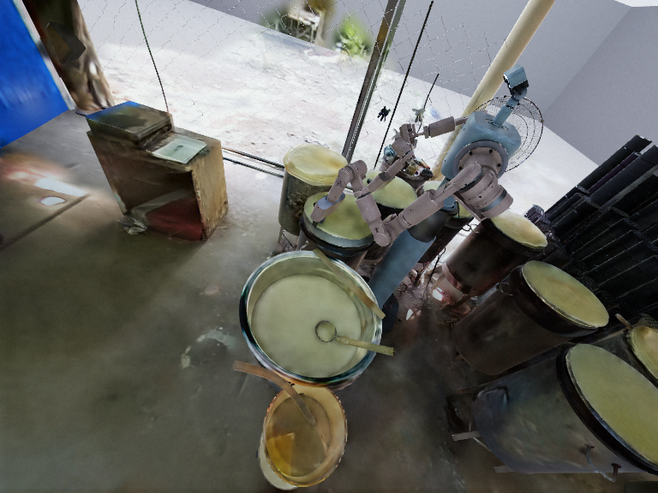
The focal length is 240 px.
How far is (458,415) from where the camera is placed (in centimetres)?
148.6

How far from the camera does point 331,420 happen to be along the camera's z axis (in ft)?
2.791

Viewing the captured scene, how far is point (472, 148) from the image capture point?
82.3cm

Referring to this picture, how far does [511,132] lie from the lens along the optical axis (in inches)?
34.21

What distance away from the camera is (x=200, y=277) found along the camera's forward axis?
1.688m

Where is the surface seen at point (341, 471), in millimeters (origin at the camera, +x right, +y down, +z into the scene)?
(61, 1109, 1182)

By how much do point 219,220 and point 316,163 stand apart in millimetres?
1085

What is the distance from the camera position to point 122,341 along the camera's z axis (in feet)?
4.335

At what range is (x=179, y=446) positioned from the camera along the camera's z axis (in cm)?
109.7

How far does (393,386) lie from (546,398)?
0.770 metres

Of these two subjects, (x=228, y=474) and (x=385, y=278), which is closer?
(x=228, y=474)

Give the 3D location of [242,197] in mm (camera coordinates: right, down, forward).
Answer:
(-867, -491, 2392)

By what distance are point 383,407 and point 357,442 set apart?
0.237m

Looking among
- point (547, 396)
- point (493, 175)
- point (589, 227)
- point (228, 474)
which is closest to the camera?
point (493, 175)

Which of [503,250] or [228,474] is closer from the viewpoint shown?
[228,474]

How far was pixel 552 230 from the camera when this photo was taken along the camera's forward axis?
5.794 feet

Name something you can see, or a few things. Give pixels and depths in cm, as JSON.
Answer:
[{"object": "large dark cylinder", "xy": [470, 276], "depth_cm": 177.1}, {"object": "yellow-green disc", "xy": [623, 412], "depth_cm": 83.5}]

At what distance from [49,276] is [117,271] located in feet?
1.098
